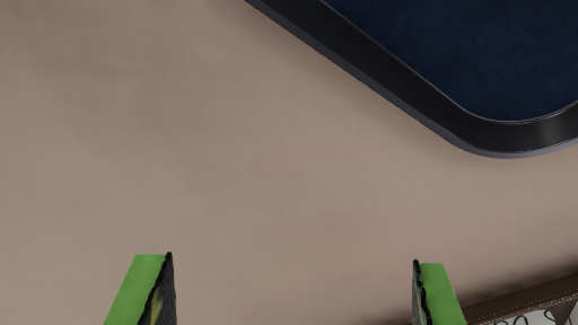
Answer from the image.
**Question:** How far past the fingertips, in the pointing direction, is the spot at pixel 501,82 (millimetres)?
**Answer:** I'd say 170 millimetres.

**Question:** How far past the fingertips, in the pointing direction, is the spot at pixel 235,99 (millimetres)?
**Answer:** I'd say 168 millimetres.

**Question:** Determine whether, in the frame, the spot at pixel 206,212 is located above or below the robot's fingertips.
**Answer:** The spot at pixel 206,212 appears above the robot's fingertips in the frame.

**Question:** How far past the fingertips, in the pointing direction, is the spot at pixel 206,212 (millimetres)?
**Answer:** I'd say 185 millimetres.

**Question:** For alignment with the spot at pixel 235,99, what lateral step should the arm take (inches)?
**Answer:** Around 0.9 inches left.

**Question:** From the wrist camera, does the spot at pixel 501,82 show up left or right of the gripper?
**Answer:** Right, as far as I can tell.

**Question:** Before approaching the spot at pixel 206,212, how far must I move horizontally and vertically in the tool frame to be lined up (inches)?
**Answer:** Move 1.6 inches left and 2.6 inches down.

